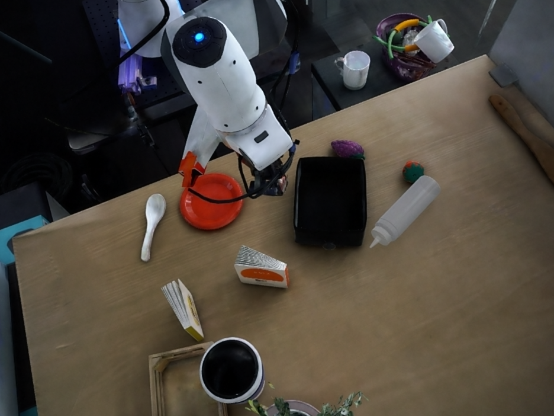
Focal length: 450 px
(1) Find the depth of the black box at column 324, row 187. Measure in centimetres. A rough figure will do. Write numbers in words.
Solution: Ninety-five centimetres.
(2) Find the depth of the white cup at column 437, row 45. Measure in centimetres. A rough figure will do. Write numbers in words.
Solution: One hundred sixteen centimetres.
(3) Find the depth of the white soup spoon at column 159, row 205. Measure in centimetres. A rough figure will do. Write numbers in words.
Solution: Ninety-six centimetres.
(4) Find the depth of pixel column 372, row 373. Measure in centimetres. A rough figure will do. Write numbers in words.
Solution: Seventy-eight centimetres.
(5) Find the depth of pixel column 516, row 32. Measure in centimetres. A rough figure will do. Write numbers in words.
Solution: One hundred centimetres.
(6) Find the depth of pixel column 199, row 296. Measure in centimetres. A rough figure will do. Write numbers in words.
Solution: Eighty-seven centimetres.
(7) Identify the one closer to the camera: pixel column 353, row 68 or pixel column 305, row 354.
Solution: Pixel column 305, row 354.
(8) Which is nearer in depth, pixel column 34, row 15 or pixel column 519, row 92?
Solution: Pixel column 519, row 92.
